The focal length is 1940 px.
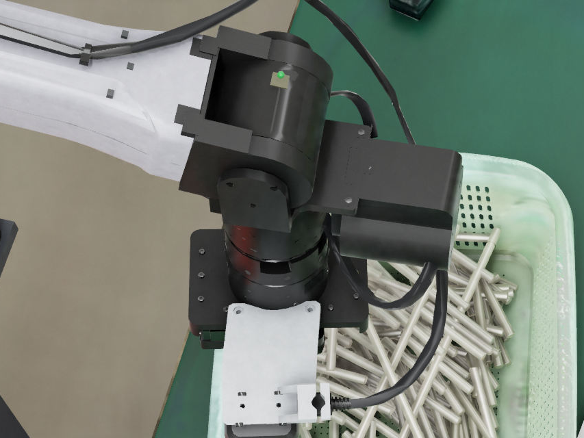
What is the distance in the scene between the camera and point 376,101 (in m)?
1.388

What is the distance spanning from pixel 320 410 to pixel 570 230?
252 mm

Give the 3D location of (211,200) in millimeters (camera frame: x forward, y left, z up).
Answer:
(1037, 43, 10)

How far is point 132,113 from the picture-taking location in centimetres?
93.3

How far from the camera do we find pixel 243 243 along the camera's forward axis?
40.96 inches

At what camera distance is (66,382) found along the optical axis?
2138 mm

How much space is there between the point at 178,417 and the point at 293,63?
1.334 ft

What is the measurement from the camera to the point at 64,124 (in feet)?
3.129

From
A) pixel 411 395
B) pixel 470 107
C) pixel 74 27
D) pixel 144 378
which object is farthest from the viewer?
pixel 144 378

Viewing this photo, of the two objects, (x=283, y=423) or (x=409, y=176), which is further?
(x=283, y=423)

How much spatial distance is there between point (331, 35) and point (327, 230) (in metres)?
0.392

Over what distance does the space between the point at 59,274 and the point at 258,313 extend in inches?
45.03

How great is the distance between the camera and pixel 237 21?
2324 mm

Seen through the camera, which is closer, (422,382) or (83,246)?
(422,382)

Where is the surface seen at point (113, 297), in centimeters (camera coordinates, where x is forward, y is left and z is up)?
(217.8, 20.1, -8.8)

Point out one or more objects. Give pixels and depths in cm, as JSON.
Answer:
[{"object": "silver rod", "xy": [422, 395], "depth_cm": 125.3}, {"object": "off-white rod", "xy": [333, 330], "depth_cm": 128.0}]

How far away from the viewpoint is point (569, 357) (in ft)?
3.922

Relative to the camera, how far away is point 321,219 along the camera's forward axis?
104.0 cm
